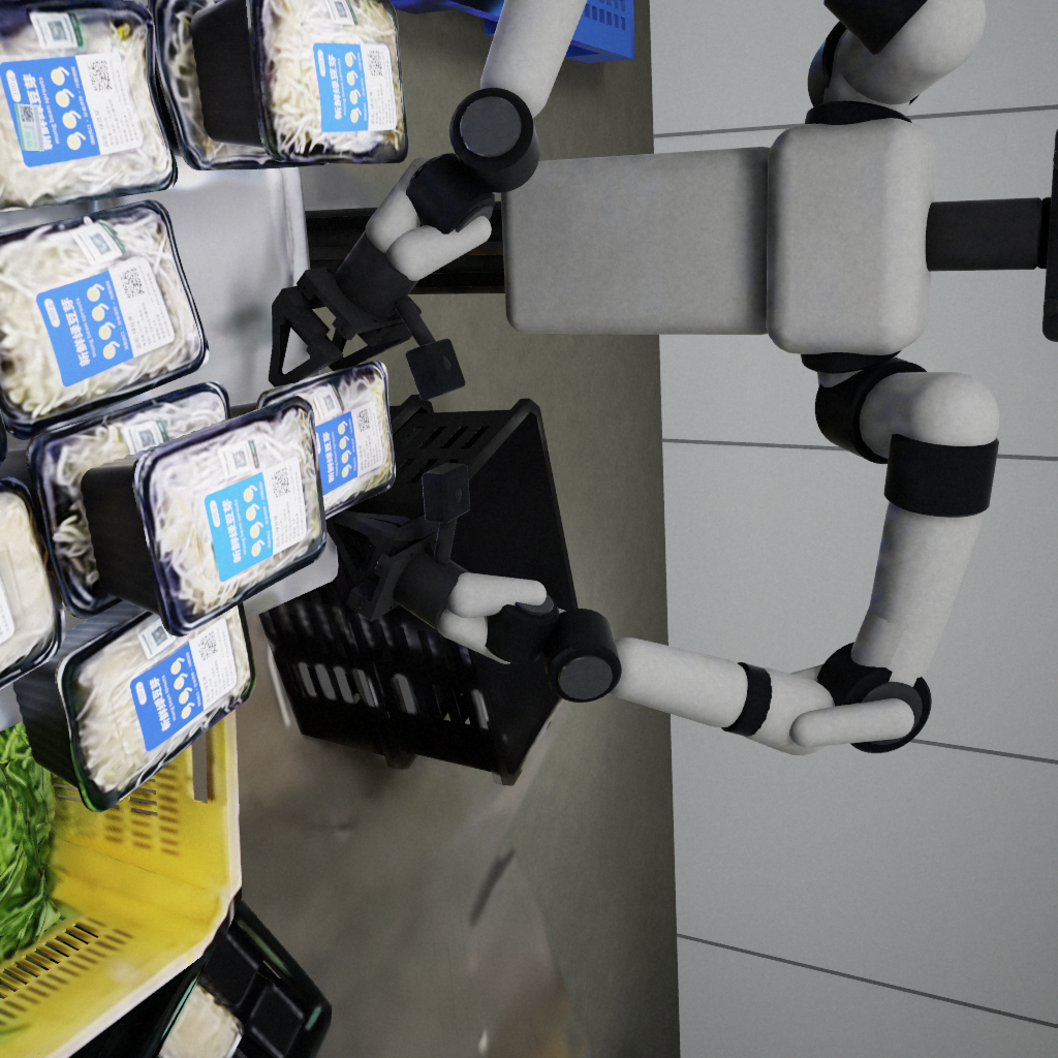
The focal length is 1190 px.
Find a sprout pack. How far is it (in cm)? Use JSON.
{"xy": [181, 559], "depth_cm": 74.3}
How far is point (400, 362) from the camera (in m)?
2.59
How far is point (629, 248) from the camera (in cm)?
113.7
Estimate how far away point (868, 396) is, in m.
1.06
